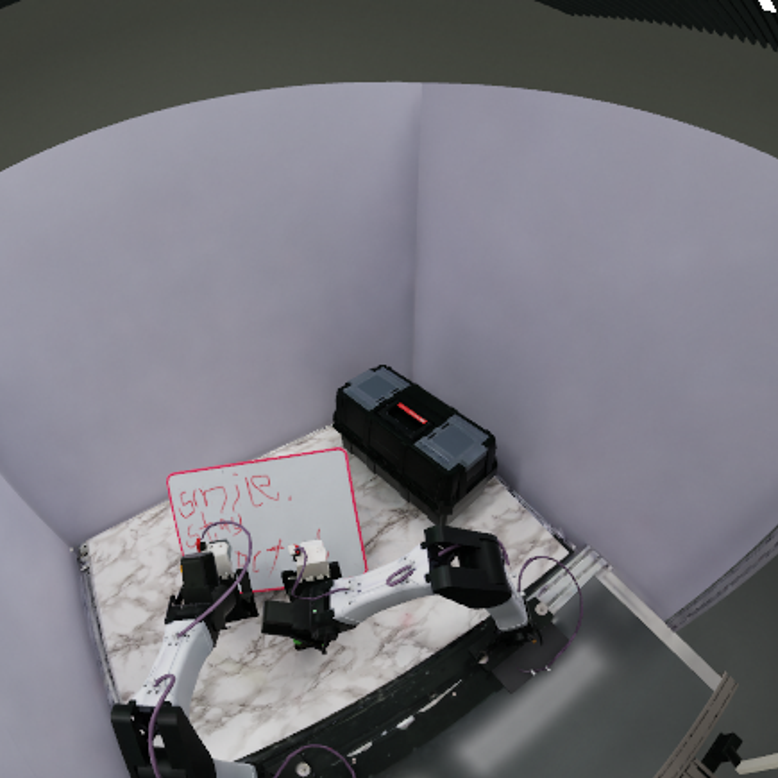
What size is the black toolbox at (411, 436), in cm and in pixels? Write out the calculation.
Real span ≈ 43.8 cm
Endpoints: (346, 382), (480, 493)
Apparent span = √((480 − 346)² + (493 − 382)²) = 174 px
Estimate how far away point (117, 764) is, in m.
0.52
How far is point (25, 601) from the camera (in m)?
0.56
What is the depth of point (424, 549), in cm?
53.1
